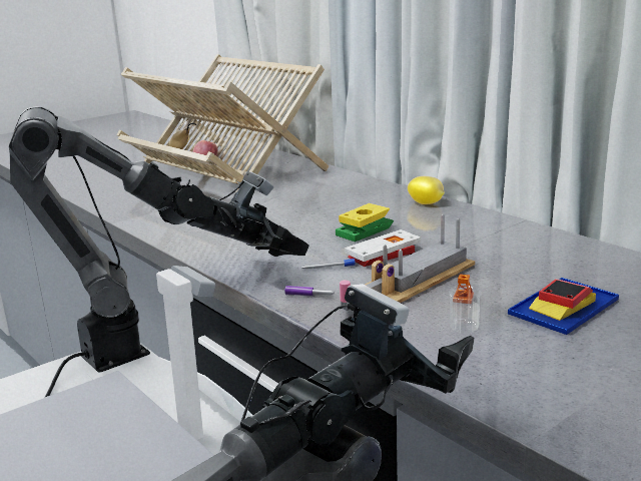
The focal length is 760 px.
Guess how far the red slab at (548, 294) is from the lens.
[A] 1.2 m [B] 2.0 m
A
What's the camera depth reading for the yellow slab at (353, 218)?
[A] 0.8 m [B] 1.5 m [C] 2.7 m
B
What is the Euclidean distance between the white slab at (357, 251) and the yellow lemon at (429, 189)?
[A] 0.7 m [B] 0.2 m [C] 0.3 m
C
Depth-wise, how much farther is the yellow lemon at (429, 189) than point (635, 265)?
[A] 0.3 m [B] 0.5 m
A
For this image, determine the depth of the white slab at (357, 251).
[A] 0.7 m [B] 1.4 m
B
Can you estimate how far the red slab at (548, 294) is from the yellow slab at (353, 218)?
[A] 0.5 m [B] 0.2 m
A
